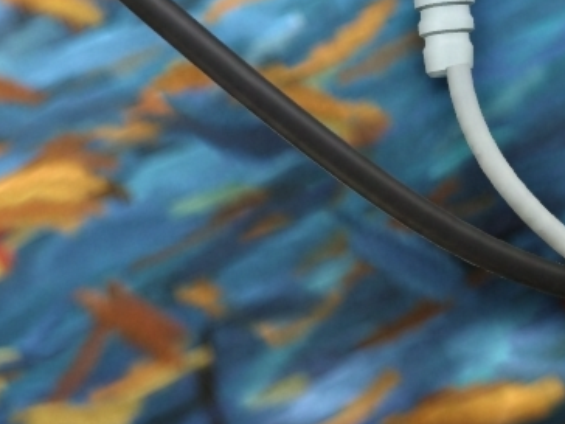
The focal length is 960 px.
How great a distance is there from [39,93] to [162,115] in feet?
0.068

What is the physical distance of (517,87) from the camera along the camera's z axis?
171mm

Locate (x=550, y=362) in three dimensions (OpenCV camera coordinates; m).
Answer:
(0.045, 0.026, 0.163)

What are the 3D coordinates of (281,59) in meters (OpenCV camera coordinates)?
(0.000, -0.026, 0.165)

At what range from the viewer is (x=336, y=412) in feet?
0.523

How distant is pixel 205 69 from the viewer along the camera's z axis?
0.145 metres

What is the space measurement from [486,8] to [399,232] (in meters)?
0.043

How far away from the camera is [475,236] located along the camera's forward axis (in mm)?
152

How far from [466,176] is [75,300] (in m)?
0.071

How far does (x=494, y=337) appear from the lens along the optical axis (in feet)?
0.544

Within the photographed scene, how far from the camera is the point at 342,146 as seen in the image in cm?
14.7

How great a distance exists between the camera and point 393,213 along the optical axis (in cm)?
15.0

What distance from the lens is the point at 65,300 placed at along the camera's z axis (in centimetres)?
15.7

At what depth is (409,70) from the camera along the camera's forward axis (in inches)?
6.62

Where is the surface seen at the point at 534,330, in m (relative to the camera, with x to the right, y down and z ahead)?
(0.044, 0.020, 0.167)
